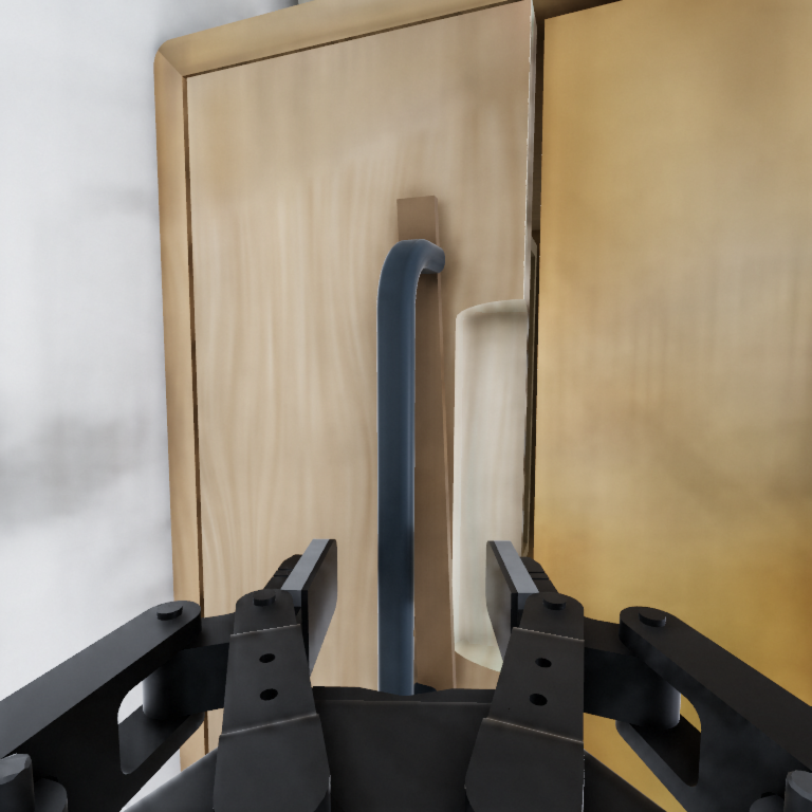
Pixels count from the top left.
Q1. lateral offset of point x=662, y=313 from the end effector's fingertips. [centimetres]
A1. right by 7.5 centimetres

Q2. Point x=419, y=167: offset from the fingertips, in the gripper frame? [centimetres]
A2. right by 0.2 centimetres; up by 13.1 centimetres; forward by 3.1 centimetres

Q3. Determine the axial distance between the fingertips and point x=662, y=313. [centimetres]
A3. around 0.8 centimetres

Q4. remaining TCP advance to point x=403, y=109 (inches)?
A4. around 1.3 inches

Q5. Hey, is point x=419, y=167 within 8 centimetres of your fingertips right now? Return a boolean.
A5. false

